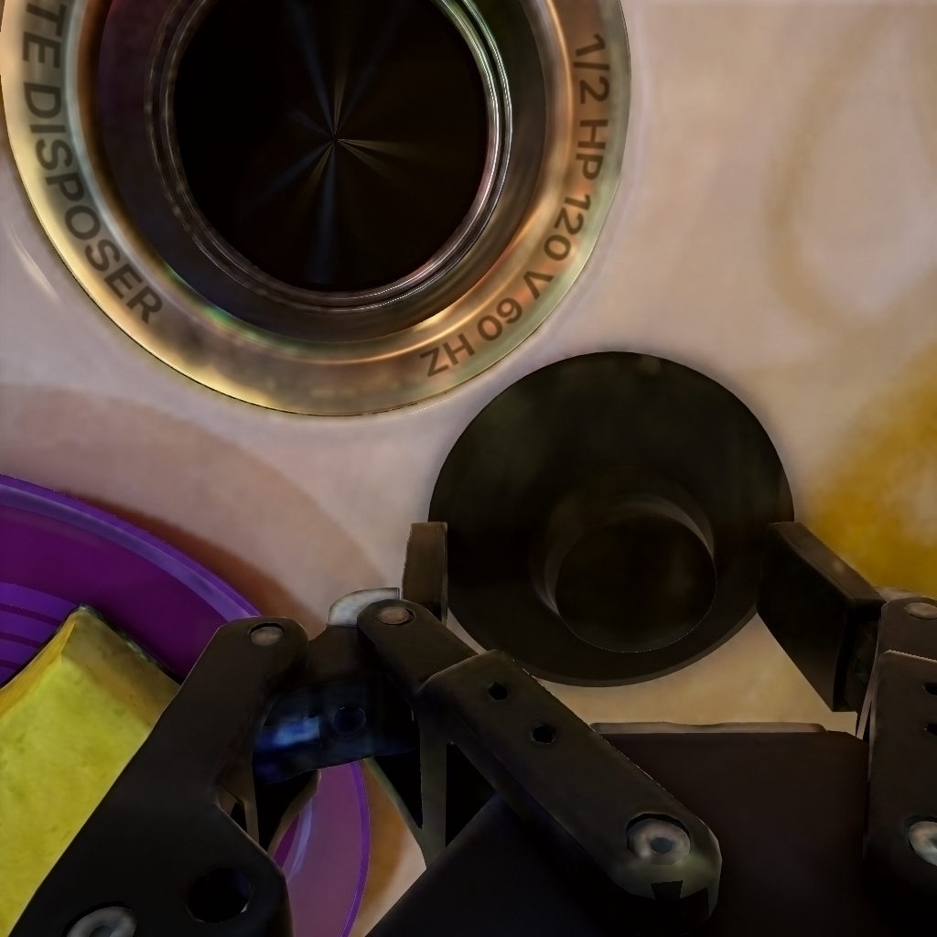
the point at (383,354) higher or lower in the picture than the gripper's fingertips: higher
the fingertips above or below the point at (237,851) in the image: above
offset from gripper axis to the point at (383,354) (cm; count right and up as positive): [-4.6, 4.3]
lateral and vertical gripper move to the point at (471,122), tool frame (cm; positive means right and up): [-2.6, 9.3]
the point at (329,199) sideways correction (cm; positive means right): -6.3
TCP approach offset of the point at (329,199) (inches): 2.1
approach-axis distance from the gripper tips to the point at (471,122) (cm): 5.2
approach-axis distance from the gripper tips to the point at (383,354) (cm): 0.7
